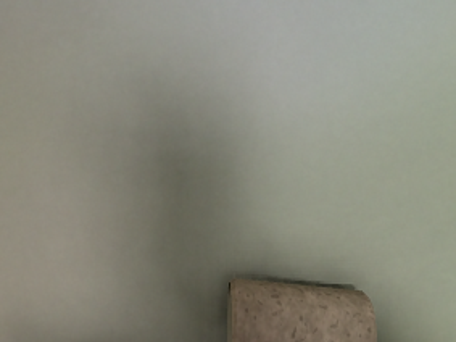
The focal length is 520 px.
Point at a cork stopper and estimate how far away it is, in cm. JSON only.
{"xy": [258, 328], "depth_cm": 11.5}
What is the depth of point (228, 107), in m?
0.128
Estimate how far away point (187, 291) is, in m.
0.136
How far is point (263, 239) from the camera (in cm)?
13.3
